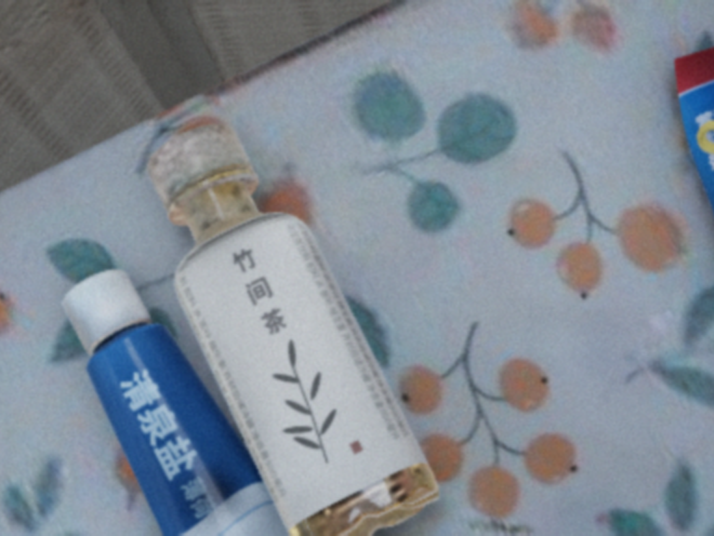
**Question:** Estimate how far from the lens the surface at (277, 281) is. Answer in millimeters.
**Answer:** Approx. 612 mm.

**Question:** What depth does the camera see the yellow drink bottle seen at (339, 402) at? Answer in millimeters.
**Answer:** Approx. 598 mm.

**Question:** Please compute the straight-line distance between the surface at (514, 436) and the yellow drink bottle seen at (339, 402). Answer in millimeters.
**Answer:** Approx. 91 mm.

